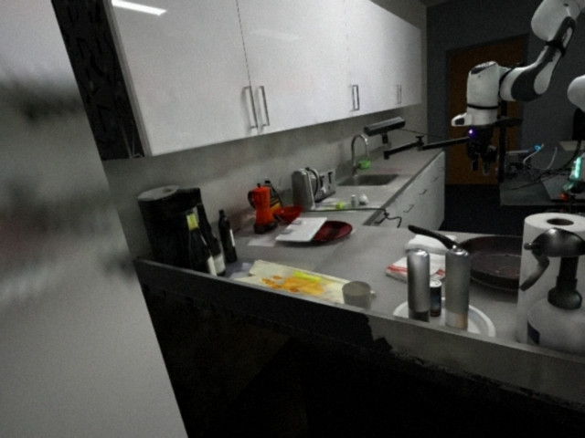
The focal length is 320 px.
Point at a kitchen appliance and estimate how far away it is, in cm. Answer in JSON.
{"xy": [299, 183], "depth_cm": 186.0}
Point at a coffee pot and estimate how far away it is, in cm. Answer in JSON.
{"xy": [258, 196], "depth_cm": 158.9}
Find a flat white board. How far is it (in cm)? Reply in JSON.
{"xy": [307, 225], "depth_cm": 157.9}
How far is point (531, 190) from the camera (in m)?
1.379
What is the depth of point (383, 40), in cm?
263.3
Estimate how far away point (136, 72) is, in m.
0.937
